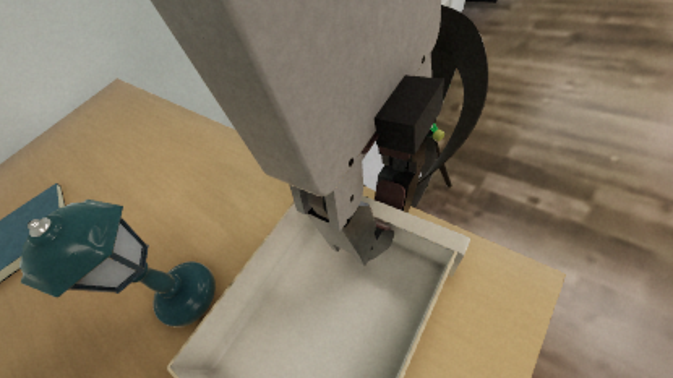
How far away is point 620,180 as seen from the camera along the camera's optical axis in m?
1.155

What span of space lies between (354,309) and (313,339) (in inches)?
1.99

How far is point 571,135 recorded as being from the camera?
130.2 centimetres

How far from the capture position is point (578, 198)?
3.730 feet

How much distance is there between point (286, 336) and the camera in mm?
277

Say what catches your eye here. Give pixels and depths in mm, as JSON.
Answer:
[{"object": "blue notebook", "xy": [4, 253], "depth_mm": 393}, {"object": "teal lamp", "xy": [68, 239], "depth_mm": 181}]

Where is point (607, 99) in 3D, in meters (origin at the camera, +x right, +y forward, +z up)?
(1.181, 1.384, 0.393)

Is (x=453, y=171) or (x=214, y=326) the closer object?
(x=214, y=326)

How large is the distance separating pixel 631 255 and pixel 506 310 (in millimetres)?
1066

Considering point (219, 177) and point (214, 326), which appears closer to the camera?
point (214, 326)

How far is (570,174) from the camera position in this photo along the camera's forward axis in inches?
47.19

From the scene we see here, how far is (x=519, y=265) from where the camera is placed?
0.303m

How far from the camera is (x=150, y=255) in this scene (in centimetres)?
37.2

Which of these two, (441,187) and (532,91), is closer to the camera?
(441,187)

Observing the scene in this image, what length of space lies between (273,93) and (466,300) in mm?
285

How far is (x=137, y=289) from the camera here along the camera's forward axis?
344 mm

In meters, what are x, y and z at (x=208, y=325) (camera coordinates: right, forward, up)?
(-0.122, 0.247, -0.128)

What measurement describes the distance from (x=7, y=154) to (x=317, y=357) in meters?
0.864
